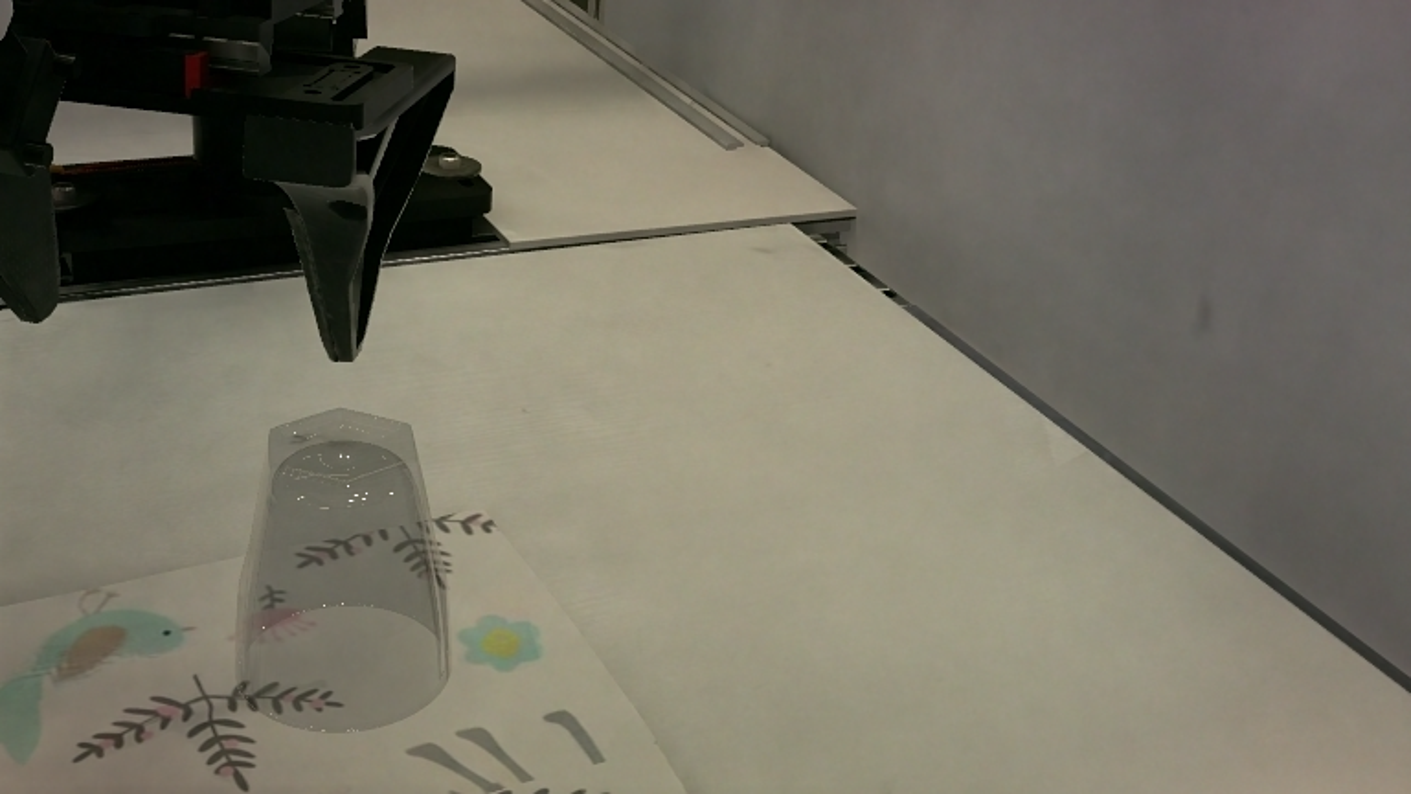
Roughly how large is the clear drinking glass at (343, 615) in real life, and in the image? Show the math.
Physical size ≈ 9.0 cm
Edge pixels: (343, 408), (343, 733)
Apparent size = 733 - 408 = 325 px
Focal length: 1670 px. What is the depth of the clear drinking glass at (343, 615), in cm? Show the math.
Depth = focal length · physical size / apparent size = 1670 · 9.0 / 325 = 46.2 cm
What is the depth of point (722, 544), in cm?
57.1
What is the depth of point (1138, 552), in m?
0.59
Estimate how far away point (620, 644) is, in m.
0.52
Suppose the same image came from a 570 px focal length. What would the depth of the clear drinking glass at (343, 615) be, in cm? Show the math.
Depth = focal length · physical size / apparent size = 570 · 9.0 / 325 = 15.8 cm
